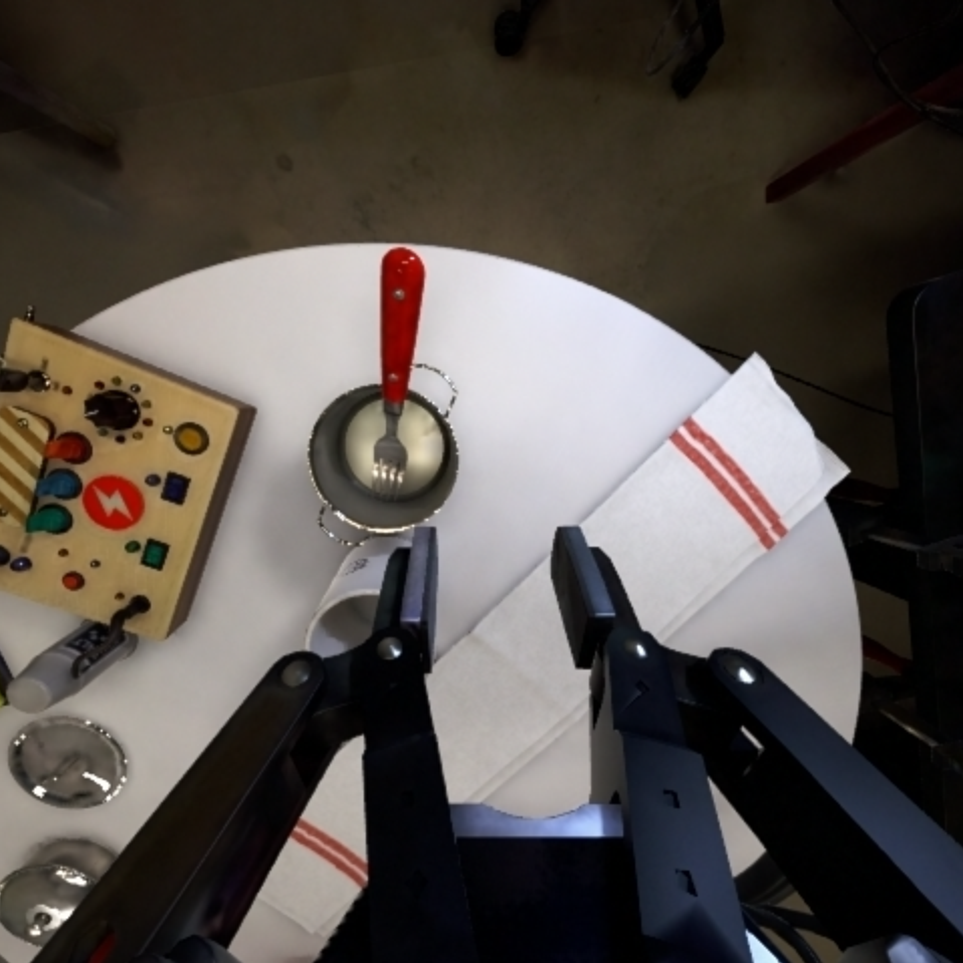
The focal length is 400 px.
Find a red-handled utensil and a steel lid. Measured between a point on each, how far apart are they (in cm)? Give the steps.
Red-handled utensil: at (395, 348), depth ≈ 20.5 cm
Steel lid: at (73, 781), depth ≈ 36.0 cm
Gap across the image ≈ 46.1 cm
Depth gap = 36.0 - 20.5 = 15.5 cm
Straight-line distance = √(gap across the image² + depth gap²) = √(46.1² + 15.5²) = 48.6 cm
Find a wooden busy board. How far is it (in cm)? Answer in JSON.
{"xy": [145, 499], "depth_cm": 28.7}
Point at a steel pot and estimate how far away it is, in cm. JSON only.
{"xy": [332, 479], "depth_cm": 28.4}
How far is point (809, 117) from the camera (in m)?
0.945
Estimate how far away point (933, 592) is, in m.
0.348
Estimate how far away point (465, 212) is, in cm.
94.4
